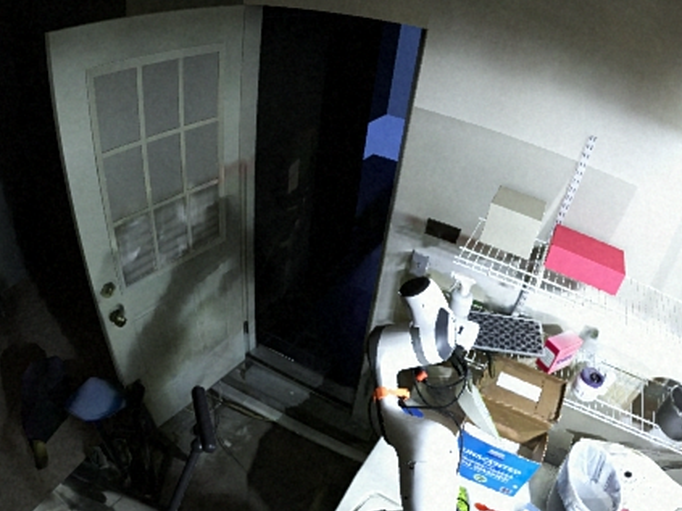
**Question:** How far into the scene is point 540,66, counting from the camera? [m]
**Answer:** 1.27 meters

**Question:** How far into the scene is point 171,487, counting from the camera? [m]
**Answer:** 2.14 meters

**Question:** How far into the scene is point 187,202, counting from the camera? [m]
**Answer:** 1.87 meters

**Question:** How far into the scene is the trash can seen at 587,476, counting from the camera? [m]
**Answer:** 1.32 meters

**Question:** How far into the scene is the box seen at 524,211, counting from the camera? [m]
**Answer:** 1.35 meters

**Question:** How far into the scene is point 624,81, counting from the camera? [m]
**Answer:** 1.15 meters

**Question:** Camera distance of the grey pot seen at 663,415? [m]
**Answer:** 1.28 meters

